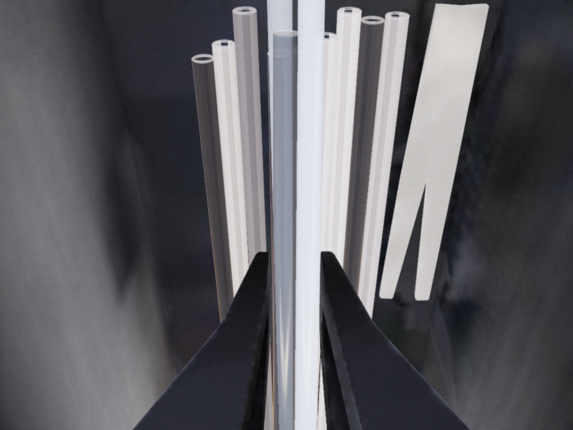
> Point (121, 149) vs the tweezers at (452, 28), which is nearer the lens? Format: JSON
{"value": "tweezers at (452, 28)"}
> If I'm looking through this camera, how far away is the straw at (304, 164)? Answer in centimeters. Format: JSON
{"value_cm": 12}
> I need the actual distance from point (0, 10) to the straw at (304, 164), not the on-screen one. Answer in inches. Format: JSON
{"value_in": 3}
